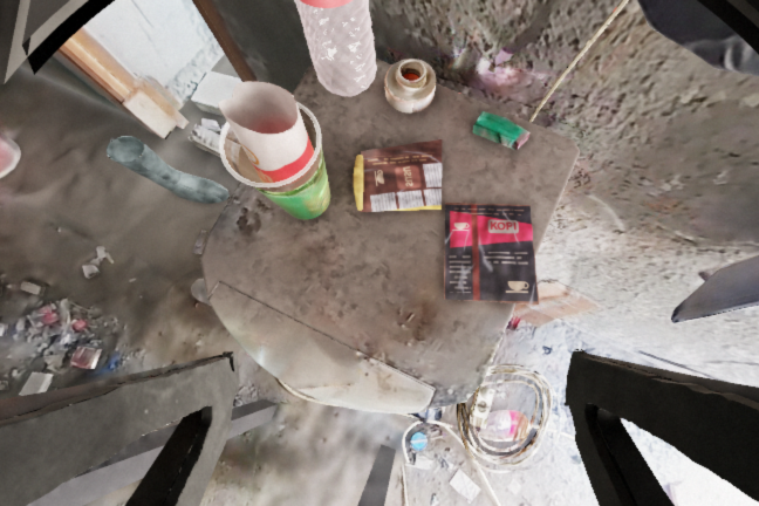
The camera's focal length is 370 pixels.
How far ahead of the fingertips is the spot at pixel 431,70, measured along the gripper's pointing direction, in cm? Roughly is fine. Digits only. 35
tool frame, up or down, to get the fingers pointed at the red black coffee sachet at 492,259 down
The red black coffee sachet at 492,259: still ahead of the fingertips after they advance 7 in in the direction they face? yes
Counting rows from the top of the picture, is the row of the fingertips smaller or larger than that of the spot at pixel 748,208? larger
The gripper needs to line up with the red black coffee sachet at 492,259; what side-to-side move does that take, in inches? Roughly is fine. 3 to the right
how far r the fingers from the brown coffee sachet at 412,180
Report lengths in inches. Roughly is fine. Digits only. 12
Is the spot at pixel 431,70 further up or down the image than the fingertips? up
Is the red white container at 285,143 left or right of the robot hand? left
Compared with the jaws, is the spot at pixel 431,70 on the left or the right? right
